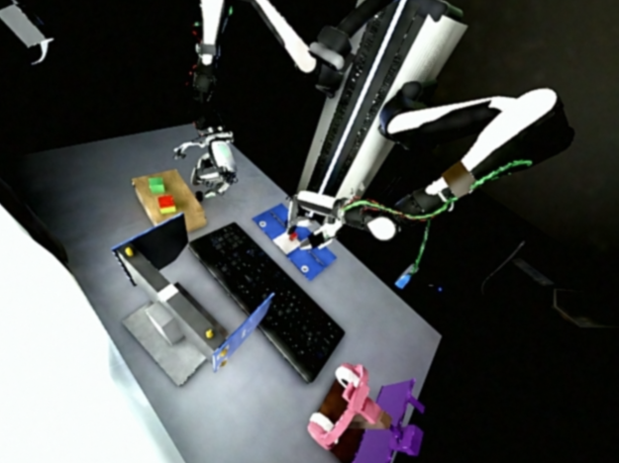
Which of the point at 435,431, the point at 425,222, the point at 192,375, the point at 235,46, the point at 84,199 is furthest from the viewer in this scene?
the point at 425,222

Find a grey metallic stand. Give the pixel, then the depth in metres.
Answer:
(172,344), 0.529 metres

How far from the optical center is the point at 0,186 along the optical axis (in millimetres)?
428

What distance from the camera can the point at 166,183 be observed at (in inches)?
27.21

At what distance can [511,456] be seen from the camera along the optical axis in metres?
0.668

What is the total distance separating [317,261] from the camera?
74.7 centimetres

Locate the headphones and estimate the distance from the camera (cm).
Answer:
(324, 426), 43.4 cm

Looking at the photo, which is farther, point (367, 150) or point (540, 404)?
point (540, 404)

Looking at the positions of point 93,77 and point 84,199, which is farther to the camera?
point 93,77

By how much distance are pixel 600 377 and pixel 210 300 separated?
4.134ft

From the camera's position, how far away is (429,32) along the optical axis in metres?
0.475

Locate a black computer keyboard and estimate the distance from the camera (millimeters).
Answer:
(237, 260), 655 millimeters

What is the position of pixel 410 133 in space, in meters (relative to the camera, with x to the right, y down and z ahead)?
(0.234, -0.229, 0.505)

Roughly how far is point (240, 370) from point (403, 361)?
0.411 m

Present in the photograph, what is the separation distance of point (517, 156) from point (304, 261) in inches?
21.99

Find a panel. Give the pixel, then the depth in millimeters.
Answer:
[161,243], 522 millimeters

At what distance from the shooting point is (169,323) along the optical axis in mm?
447

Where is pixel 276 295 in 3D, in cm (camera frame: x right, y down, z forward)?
(-7.9, 15.7, 63.1)

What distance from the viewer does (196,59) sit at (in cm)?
103.0

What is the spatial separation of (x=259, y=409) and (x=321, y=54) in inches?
28.55

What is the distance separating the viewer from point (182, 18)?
87.8 centimetres
